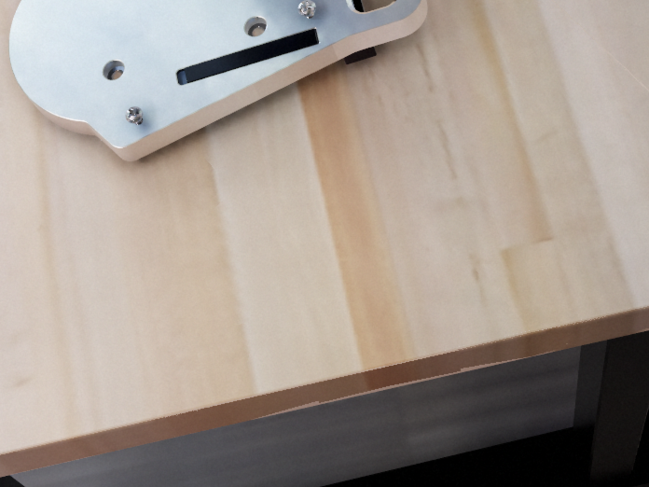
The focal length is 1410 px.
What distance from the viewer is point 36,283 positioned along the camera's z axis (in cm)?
91.5

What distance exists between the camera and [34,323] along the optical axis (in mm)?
903

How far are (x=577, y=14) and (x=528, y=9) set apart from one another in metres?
0.03

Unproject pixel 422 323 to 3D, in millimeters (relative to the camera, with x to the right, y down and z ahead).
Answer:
(61, 49, 868)

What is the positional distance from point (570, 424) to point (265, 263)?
30.48 inches

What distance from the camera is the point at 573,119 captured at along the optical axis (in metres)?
0.91

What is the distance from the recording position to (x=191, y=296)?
2.941 ft

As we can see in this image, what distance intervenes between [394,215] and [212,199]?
12.1 cm

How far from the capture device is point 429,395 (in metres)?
1.62

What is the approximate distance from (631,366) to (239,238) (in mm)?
416

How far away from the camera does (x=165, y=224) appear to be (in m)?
0.92

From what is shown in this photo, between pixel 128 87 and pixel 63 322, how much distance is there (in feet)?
0.53

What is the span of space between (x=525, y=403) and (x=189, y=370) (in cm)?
79.3

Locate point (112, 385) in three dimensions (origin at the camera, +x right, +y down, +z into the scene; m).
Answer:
(-0.132, 0.089, 0.879)

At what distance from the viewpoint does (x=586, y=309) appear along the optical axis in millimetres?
857

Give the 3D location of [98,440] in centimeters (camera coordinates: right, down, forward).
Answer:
(-14.2, 12.4, 88.1)

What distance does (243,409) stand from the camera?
88.0 centimetres

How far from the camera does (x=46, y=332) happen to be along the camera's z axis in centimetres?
90.0
